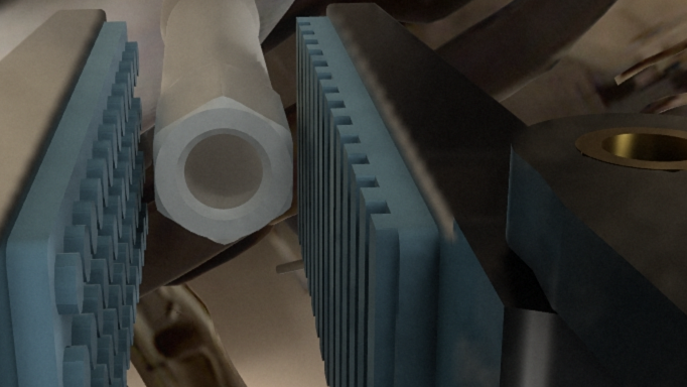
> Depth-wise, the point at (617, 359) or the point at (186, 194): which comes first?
the point at (617, 359)
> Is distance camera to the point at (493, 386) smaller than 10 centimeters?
yes
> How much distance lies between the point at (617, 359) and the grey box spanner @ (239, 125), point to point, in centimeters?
6.4 centimeters
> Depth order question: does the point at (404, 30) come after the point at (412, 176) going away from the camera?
yes
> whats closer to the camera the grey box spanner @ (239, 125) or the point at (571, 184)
the point at (571, 184)
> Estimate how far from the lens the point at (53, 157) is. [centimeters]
7.0 centimeters
